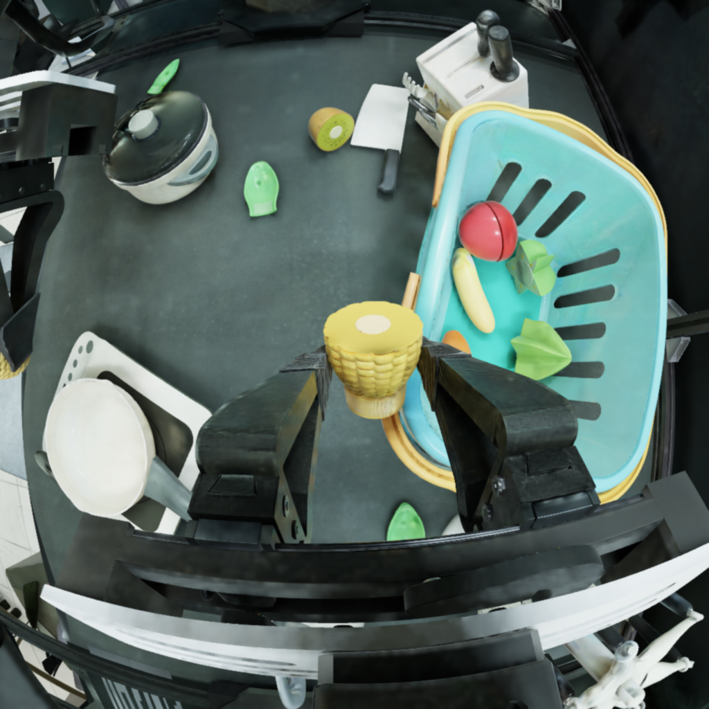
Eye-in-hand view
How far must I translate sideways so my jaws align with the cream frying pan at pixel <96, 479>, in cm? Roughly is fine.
My estimate is 24 centimeters to the left.
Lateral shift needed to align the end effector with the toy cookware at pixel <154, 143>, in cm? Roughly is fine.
My estimate is 18 centimeters to the left.
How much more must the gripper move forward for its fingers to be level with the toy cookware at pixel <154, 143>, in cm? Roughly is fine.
19 centimeters more.
